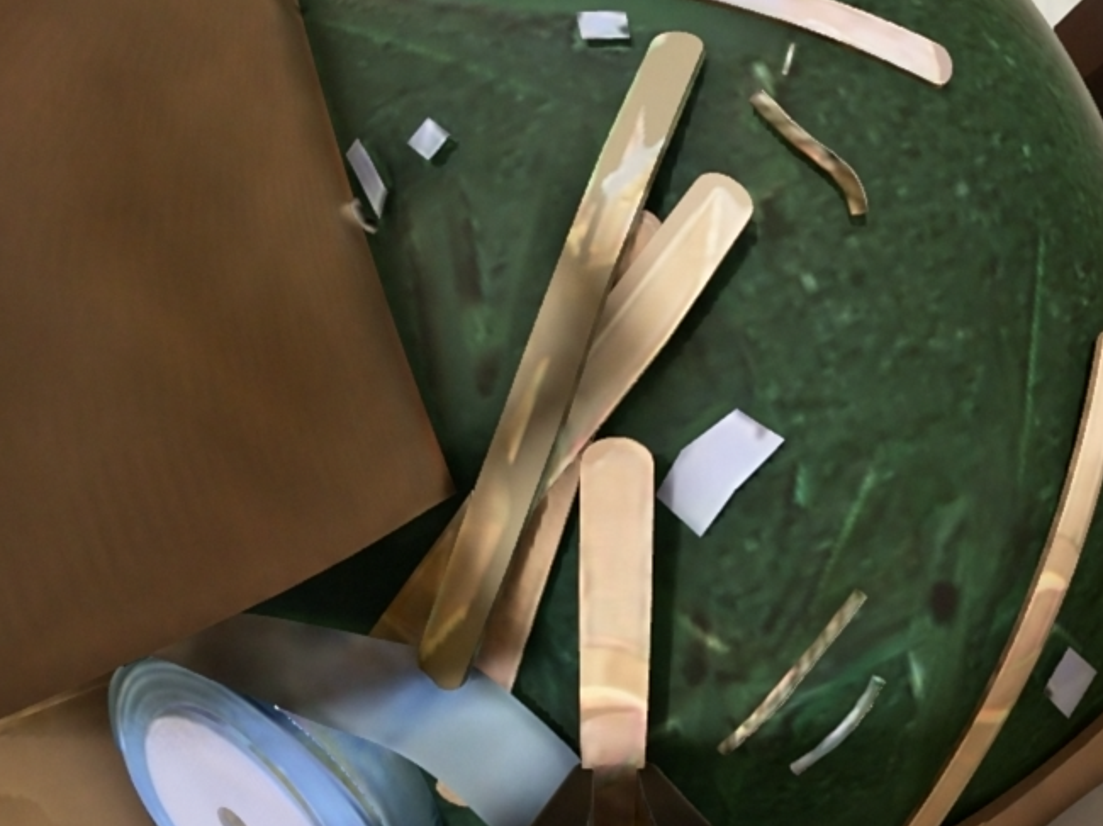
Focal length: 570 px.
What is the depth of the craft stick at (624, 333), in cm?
8.5
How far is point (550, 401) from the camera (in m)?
0.09
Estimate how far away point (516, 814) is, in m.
0.08
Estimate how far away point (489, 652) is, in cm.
9.2
